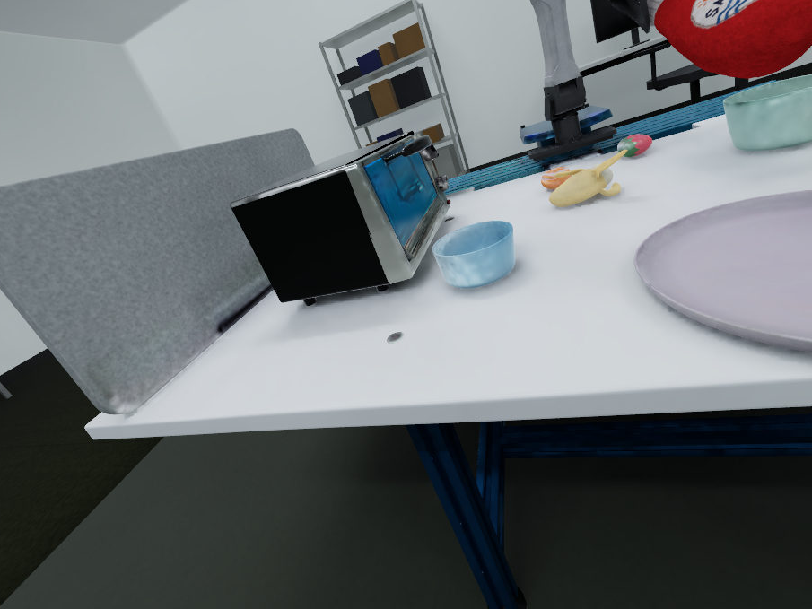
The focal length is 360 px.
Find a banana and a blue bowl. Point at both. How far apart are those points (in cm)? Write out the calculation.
Banana: at (593, 176), depth: about 60.4 cm
Blue bowl: at (491, 258), depth: about 45.7 cm
Offset across the image: about 25.0 cm
Depth offset = 60.4 - 45.7 = 14.7 cm
Distance = sqrt(offset across the image^2 + depth offset^2) = sqrt(25.0^2 + 14.7^2) = 29.0 cm
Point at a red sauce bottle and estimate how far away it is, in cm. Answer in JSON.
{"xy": [749, 13], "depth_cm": 32.7}
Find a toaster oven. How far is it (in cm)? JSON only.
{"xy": [363, 225], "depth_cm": 50.9}
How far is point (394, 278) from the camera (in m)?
0.535
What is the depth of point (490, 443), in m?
0.766
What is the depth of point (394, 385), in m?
0.360
